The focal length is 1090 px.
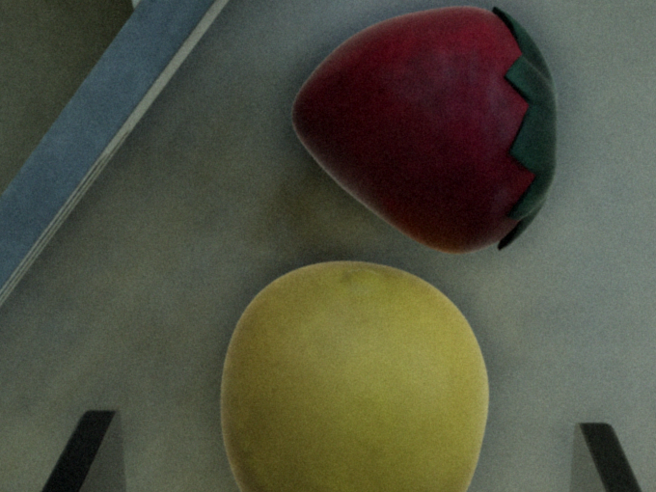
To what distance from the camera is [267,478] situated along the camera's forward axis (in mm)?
204

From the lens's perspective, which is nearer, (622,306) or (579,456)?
(579,456)

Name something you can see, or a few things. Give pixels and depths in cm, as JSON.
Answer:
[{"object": "red fruit", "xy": [401, 117], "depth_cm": 18.9}, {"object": "lemon", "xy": [383, 442], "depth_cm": 19.3}]

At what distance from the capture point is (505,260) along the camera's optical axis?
0.239m

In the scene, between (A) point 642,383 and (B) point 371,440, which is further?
(A) point 642,383

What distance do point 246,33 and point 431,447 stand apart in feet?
0.301

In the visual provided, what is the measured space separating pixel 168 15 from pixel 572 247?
0.357 feet

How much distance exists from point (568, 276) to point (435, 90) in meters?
0.071

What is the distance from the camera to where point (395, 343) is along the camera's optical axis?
0.196 metres

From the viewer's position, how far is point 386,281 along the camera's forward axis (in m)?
0.205

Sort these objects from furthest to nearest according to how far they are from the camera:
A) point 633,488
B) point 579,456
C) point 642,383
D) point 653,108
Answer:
point 642,383 → point 653,108 → point 579,456 → point 633,488

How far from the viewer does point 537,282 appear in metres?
0.240

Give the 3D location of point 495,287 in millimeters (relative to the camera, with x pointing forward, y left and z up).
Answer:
(241, -37, -9)

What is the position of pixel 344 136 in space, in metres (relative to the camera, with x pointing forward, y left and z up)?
(0.197, -0.003, 0.020)

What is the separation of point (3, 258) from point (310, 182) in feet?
0.238

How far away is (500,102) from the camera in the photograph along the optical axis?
186 mm

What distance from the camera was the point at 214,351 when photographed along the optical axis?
248mm

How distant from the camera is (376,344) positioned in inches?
7.69
